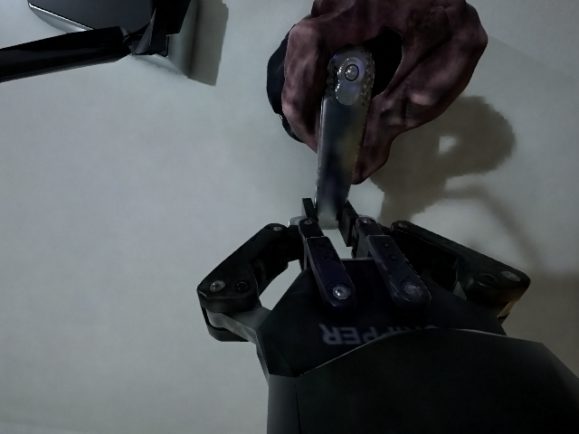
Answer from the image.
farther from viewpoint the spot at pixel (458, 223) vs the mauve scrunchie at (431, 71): The spot at pixel (458, 223).
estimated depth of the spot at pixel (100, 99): 175 mm.
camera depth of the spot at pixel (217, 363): 321 mm.
